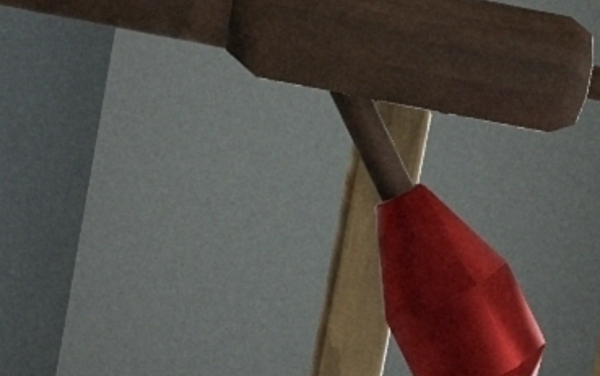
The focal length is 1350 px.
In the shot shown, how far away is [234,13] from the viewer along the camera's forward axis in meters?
0.146

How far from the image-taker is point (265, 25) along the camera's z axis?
14.4cm

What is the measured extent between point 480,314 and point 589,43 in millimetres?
32

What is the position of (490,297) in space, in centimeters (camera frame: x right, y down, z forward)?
(2.1, 1.2, 14.5)

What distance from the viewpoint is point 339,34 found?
0.144m

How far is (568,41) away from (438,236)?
0.025 meters

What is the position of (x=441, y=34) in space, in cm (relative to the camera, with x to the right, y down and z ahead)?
(1.5, -1.6, 14.4)

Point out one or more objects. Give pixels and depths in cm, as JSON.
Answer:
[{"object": "red teardrop-shaped bulb", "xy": [438, 293], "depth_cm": 14.5}]

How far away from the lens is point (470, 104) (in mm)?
147

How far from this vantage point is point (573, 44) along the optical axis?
0.145 meters

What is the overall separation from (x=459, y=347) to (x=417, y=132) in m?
0.051

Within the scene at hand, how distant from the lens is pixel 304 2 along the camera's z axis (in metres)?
0.144

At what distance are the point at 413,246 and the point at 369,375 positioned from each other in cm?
4.9

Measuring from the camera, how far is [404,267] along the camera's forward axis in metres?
0.147

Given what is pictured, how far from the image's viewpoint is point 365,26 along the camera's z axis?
144 mm
